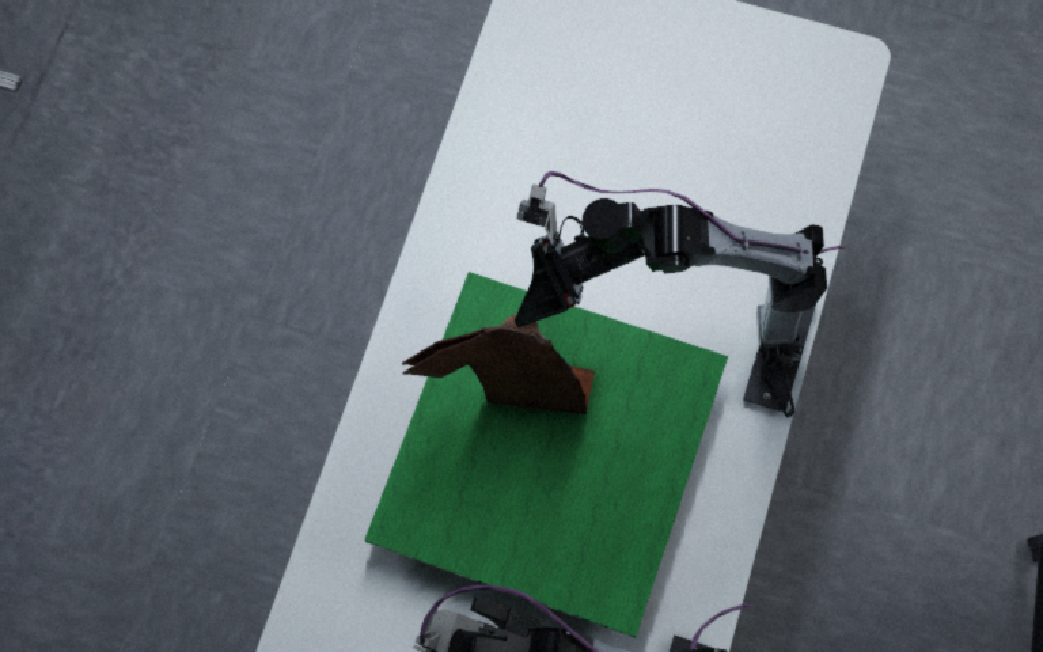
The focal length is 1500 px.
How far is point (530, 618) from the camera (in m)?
2.08
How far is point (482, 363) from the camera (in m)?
2.28
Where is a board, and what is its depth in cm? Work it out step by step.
Position in the image: (583, 516)
Opposite edges: (415, 408), (681, 497)
Size in the image = √((681 - 415)² + (497 - 408)²) = 280 px
Physical size ≈ 45.5 cm
Distance from the camera = focal length · physical size / size in the image = 1500 · 45.5 / 280 = 243.8 cm
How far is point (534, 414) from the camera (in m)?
2.46
